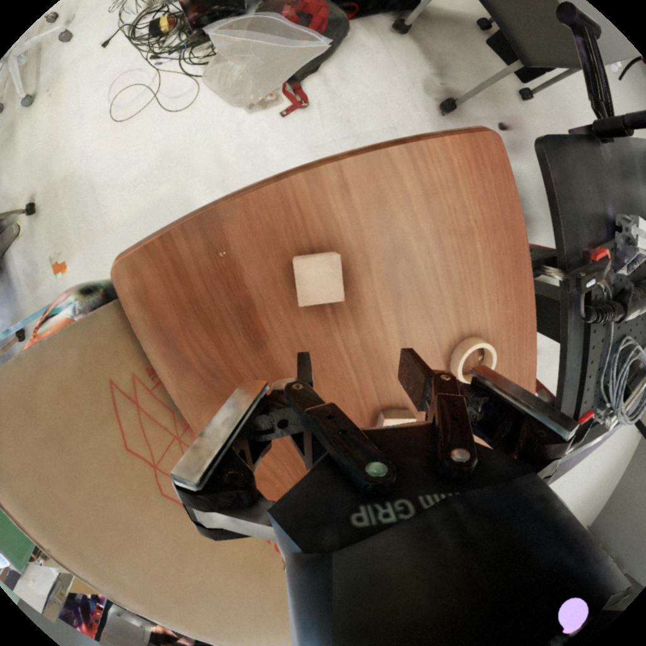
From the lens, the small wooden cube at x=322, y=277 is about 168 mm away.
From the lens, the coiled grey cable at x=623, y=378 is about 255 mm away.
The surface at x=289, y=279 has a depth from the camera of 196 mm.
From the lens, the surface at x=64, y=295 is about 165 mm away.
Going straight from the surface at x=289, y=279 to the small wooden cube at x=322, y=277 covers 37 mm.
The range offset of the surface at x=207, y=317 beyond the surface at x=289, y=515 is 138 mm.
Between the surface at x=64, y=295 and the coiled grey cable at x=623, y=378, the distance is 676 mm.
